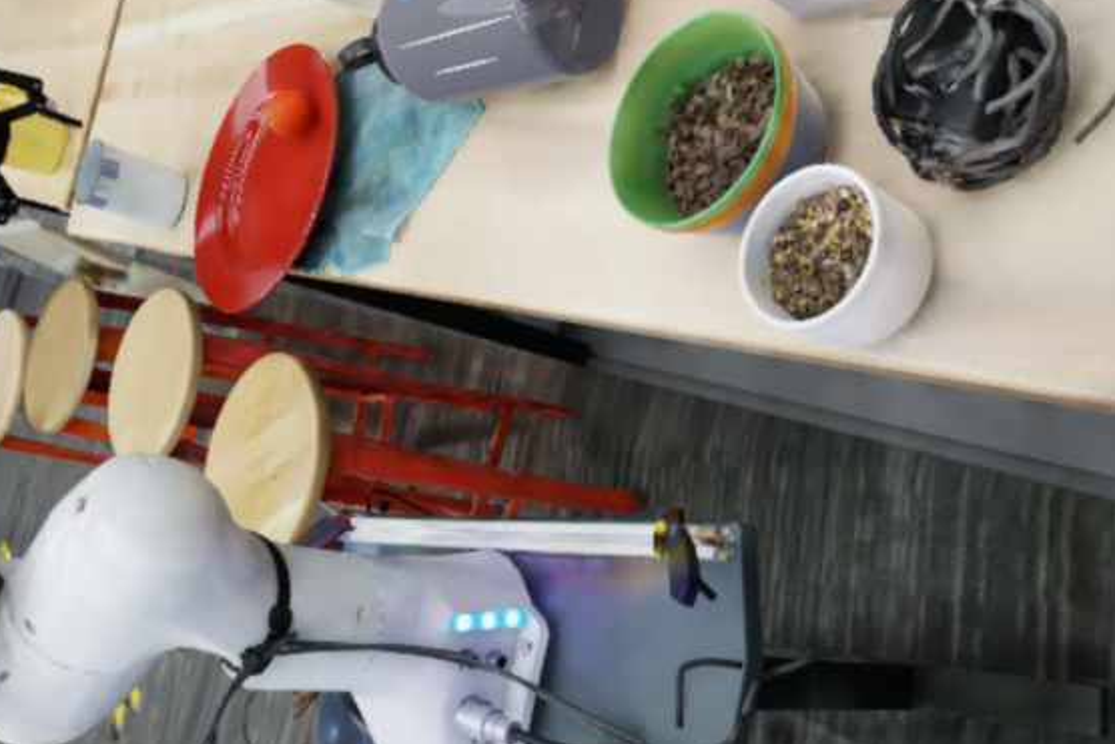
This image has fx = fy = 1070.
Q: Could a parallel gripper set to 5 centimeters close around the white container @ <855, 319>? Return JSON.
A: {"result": false}
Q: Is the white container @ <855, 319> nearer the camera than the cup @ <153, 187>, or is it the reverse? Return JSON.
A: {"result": "white container"}
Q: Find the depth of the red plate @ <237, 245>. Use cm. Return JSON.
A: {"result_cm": 104.0}
